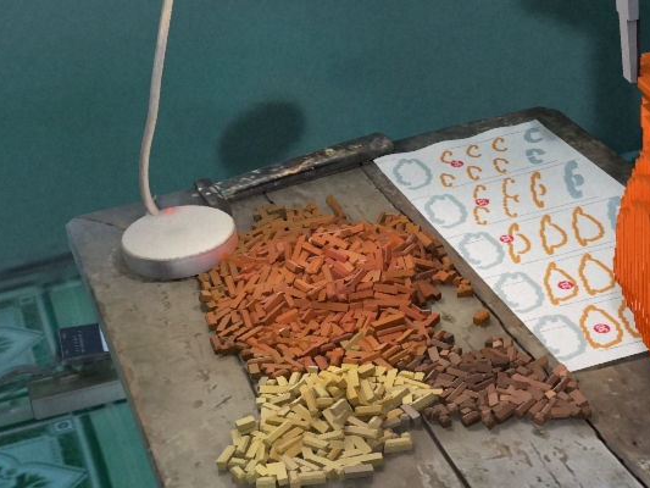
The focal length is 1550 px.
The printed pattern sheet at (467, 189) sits 4 ft from the camera.
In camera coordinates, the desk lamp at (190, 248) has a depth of 4 ft.
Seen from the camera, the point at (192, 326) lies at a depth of 4 ft.
